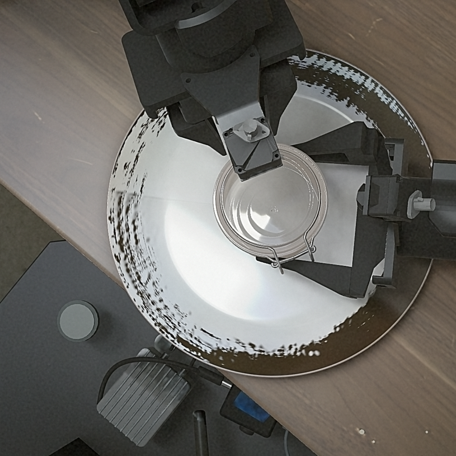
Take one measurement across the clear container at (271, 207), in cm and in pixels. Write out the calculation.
True span ≈ 8.0 cm
Edges: (245, 252), (305, 153)
Apparent span = √((305 - 245)² + (252 - 153)²) = 116 px
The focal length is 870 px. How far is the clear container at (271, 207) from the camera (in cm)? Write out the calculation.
Depth = focal length · true span / apparent span = 870 · 8.0 / 116 = 60.0 cm
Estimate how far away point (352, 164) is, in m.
0.661
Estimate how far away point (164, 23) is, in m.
0.467
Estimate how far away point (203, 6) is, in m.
0.466
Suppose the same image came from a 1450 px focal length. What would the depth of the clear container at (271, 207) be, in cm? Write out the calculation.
Depth = focal length · true span / apparent span = 1450 · 8.0 / 116 = 100.0 cm
